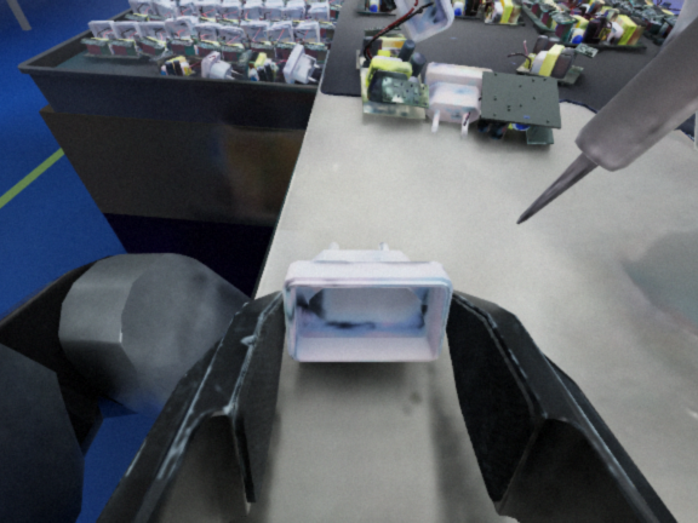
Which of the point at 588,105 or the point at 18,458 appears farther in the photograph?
the point at 588,105

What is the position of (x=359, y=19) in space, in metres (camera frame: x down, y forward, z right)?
(-0.276, 0.400, 0.011)

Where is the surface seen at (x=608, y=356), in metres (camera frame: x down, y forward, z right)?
(0.034, 0.126, 0.092)

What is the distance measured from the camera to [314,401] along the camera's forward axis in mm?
111

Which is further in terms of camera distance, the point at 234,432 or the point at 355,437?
the point at 355,437

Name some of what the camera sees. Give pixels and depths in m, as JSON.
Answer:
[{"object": "dark brown box", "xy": [124, 166], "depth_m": 0.560}, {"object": "white plug housing", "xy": [364, 306], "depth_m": 0.110}, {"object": "circuit board", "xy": [522, 95], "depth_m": 0.217}, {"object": "electronic component", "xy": [400, 97], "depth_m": 0.215}]

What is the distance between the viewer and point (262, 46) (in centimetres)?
47.5

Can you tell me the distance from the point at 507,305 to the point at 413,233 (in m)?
0.052

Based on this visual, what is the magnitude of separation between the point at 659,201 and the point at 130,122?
0.600 meters

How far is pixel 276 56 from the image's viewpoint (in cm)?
49.1

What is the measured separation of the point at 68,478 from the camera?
0.146 metres

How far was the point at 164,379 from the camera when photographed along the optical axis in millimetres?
187

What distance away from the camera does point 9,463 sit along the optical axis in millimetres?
119

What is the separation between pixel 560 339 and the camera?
13.0 cm

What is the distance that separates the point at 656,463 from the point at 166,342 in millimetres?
209

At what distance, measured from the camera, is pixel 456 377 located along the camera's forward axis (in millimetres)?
90

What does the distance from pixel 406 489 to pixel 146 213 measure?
2.228ft

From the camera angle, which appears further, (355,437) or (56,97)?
(56,97)
